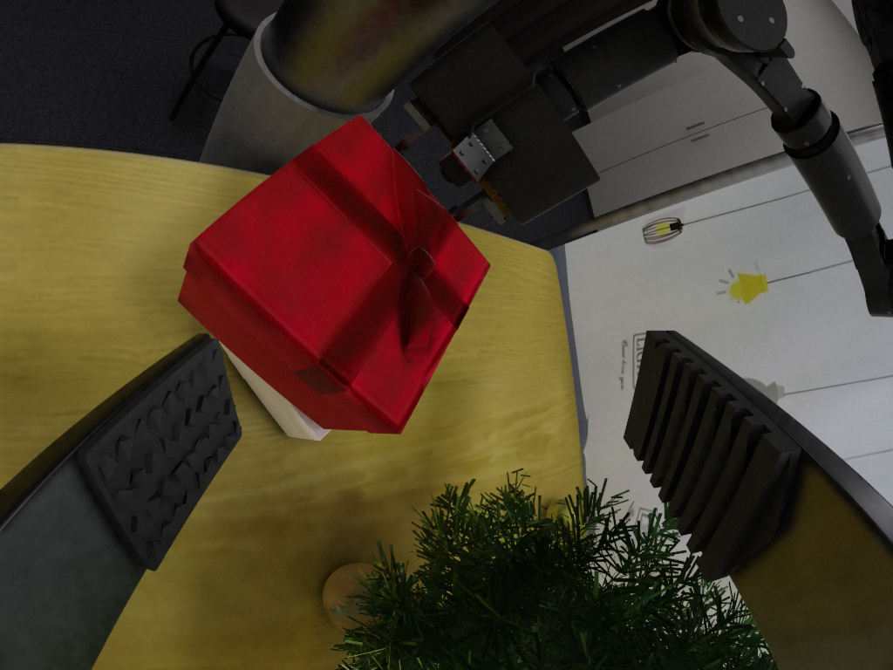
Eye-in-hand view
(1) The point at column 346, row 548: lateral and vertical shift needed to align the TCP?
[A] right 9.9 cm, down 30.1 cm [B] left 9.9 cm, up 30.1 cm [C] right 9.9 cm, up 30.1 cm [D] left 9.9 cm, down 30.1 cm
Solution: [D] left 9.9 cm, down 30.1 cm
(2) What's the left/right, up/down, in/out move that gets the jaws onto the point at column 818, row 191?
[A] right 30.7 cm, up 6.7 cm, forward 17.4 cm [B] left 30.7 cm, down 6.7 cm, forward 17.4 cm [C] right 30.7 cm, down 6.7 cm, forward 17.4 cm [D] left 30.7 cm, up 6.7 cm, forward 17.4 cm
Solution: [A] right 30.7 cm, up 6.7 cm, forward 17.4 cm
(3) The red gift box lid at column 372, row 326: left or right of the hand?
[A] right [B] left
Solution: [B] left
